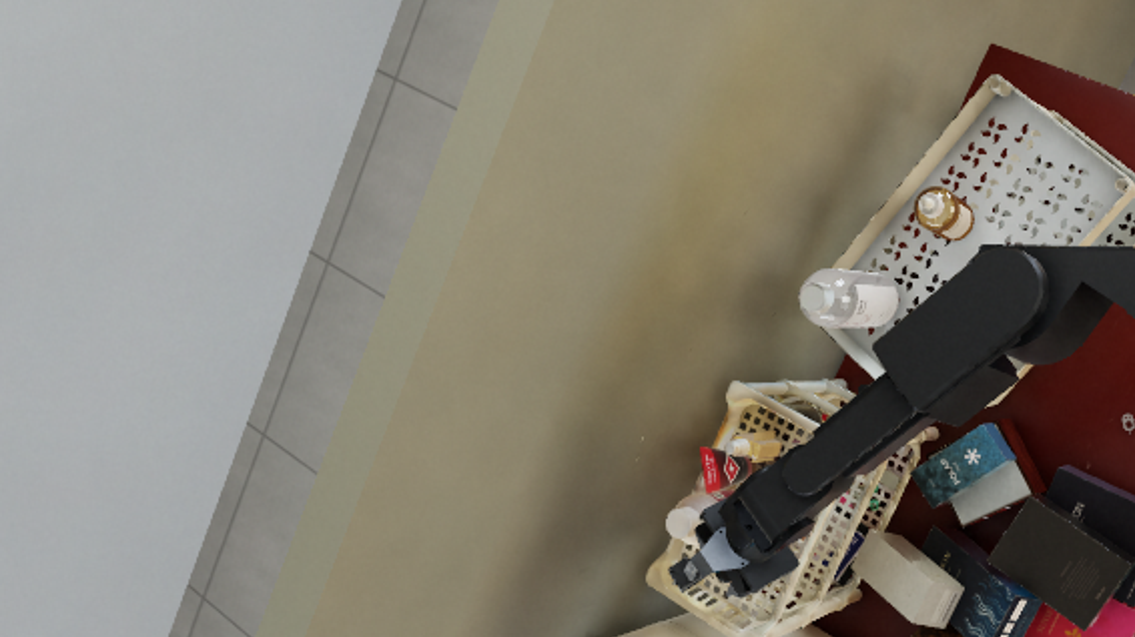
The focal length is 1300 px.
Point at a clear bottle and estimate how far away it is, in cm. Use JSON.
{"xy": [863, 299], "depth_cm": 141.4}
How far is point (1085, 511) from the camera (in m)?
1.630
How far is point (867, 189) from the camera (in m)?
1.646
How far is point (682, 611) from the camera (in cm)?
179.6
